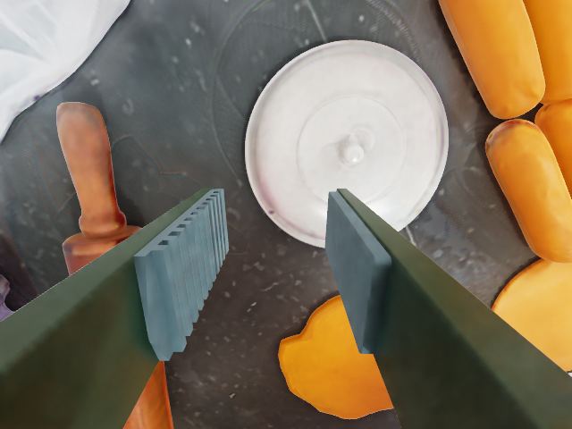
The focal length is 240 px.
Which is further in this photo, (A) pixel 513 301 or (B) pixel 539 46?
(A) pixel 513 301

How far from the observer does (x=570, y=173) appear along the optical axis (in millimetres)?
175

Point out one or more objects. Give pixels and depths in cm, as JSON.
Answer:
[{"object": "dough roll", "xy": [528, 159], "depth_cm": 16.7}, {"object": "white pot lid", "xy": [391, 117], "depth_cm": 16.6}, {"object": "brown wooden rolling pin", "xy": [86, 171], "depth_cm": 16.4}]

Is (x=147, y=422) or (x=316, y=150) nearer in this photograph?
(x=316, y=150)

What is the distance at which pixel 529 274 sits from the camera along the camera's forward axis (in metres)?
0.211

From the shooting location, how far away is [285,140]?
0.573 feet

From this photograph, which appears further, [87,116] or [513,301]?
[513,301]

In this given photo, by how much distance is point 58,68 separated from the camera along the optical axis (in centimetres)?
17.8

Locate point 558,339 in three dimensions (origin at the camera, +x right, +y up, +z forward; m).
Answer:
(0.259, -0.119, 0.227)

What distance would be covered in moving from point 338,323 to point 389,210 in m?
0.117

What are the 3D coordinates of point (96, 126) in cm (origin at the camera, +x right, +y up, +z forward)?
(-13.0, 6.1, 16.4)

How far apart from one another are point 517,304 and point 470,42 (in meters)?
0.225

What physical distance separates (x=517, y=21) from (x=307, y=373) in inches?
12.41

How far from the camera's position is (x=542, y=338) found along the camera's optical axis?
227 mm

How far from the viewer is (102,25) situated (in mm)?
170

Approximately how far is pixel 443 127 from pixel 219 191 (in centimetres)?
18.5

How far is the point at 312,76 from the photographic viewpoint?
16.8 centimetres

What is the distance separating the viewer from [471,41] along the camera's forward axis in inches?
6.11
